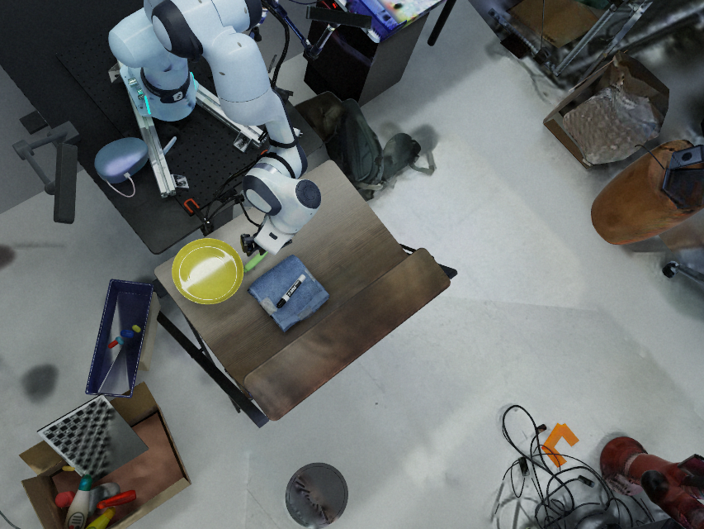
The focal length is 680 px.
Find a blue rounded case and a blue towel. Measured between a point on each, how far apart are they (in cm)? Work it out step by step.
Blue rounded case: pixel (125, 163), depth ≈ 179.5 cm
Blue towel: pixel (303, 298), depth ≈ 192.7 cm
Offset in the image plane ≈ 58.1 cm
Depth offset = 192.7 − 179.5 = 13.2 cm
Distance = √(offset in the image plane² + depth offset²) = √(58.1² + 13.2²) = 59.6 cm
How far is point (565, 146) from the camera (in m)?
3.204
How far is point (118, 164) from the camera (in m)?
1.788
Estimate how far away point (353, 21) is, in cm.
180.1
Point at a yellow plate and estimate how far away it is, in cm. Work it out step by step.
Position in the image: (214, 273)
Edges: (171, 271), (243, 271)
Size in the image = 243 − 171 = 72 px
Real size ≈ 18.5 cm
Depth = focal length × real size / size in the image = 680 × 18.5 / 72 = 174.7 cm
